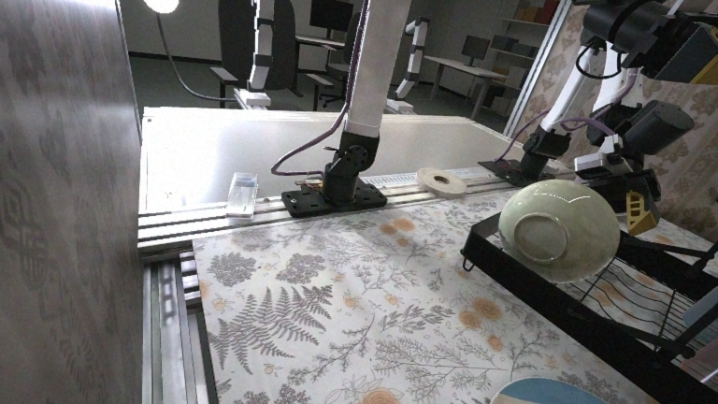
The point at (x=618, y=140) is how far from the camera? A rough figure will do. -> ~47 centimeters.
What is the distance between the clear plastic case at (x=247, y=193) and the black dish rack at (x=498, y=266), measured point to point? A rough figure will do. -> ~42 centimeters.
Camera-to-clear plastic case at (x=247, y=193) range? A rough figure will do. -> ~54 centimeters.
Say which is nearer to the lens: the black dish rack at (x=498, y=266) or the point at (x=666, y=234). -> The black dish rack at (x=498, y=266).
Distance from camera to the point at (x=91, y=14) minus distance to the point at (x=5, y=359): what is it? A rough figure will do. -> ~21 centimeters.
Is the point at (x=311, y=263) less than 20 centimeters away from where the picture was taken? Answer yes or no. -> No.
